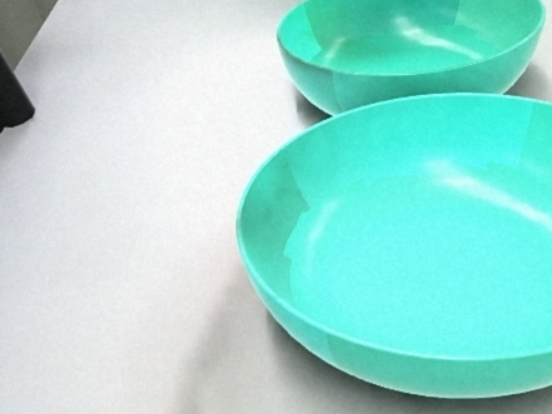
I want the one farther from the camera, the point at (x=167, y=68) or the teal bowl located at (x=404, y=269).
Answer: point at (x=167, y=68)
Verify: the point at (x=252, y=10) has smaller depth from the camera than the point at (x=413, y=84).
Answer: no
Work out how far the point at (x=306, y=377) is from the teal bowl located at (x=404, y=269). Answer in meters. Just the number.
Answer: 0.062
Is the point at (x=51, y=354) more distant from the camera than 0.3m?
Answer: no
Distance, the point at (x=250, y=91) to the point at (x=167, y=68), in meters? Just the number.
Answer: 0.079
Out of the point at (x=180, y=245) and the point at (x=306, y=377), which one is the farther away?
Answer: point at (x=180, y=245)
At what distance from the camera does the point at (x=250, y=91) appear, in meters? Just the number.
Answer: 0.404
